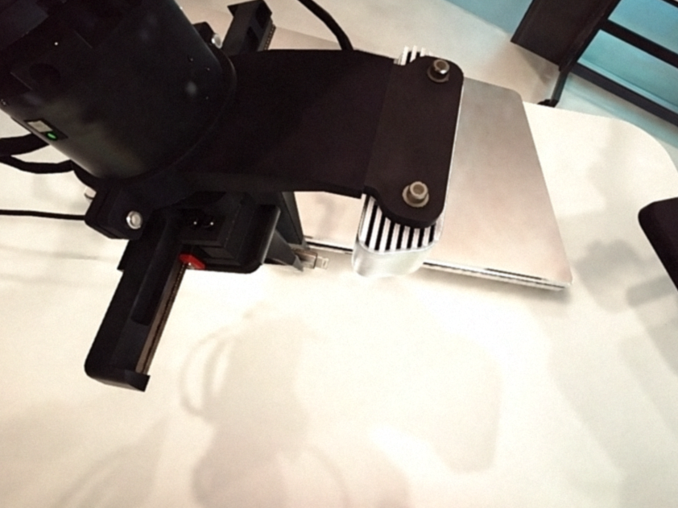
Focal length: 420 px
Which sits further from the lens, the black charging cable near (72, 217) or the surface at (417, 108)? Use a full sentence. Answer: Of the surface at (417, 108) and the black charging cable near (72, 217), the more remote from the camera is the black charging cable near (72, 217).
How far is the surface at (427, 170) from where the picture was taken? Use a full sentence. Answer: The surface at (427, 170) appears at a camera distance of 5 in.
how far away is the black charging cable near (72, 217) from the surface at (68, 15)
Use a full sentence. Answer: The distance of the surface at (68, 15) from the black charging cable near (72, 217) is about 6 in.
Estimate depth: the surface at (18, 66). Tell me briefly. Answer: The surface at (18, 66) is at a depth of 4 in.
